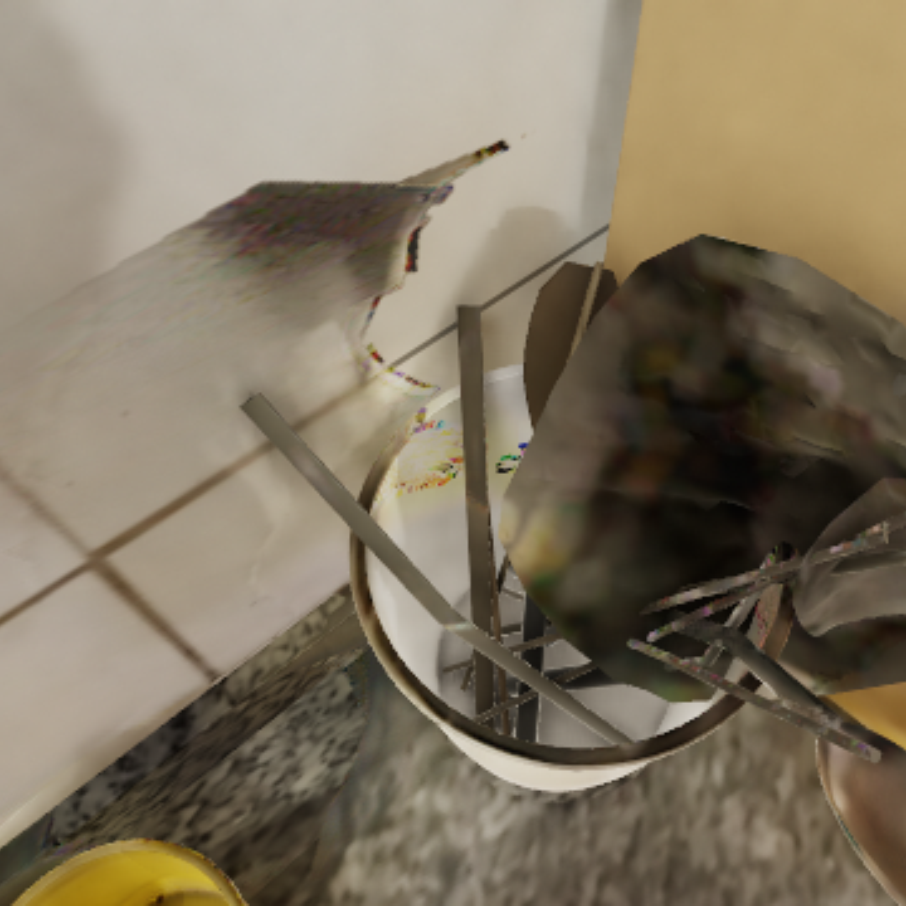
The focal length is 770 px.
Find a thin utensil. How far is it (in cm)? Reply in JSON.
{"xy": [270, 419], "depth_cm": 28.5}
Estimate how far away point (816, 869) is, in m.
0.414
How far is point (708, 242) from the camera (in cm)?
25.8
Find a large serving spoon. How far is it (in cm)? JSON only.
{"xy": [899, 846], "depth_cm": 23.4}
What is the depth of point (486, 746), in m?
0.277
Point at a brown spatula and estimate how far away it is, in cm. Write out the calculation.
Location: (549, 318)
Edge pixels: (528, 414), (570, 262)
Span in pixels = sqrt((570 - 528)**2 + (414 - 262)**2) = 158 px
Actual span ~ 7.5 cm
Distance from the camera = focal length * actual span / span in pixels = 770 * 7.5 / 158 = 36.6 cm
